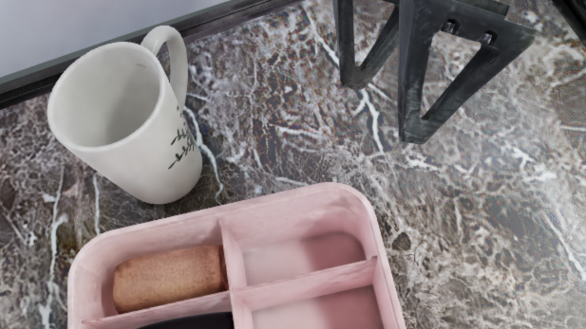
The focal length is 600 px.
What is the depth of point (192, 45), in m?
0.648
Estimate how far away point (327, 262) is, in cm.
52.0
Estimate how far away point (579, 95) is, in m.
0.564
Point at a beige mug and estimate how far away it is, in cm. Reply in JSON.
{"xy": [117, 104], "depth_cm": 53.1}
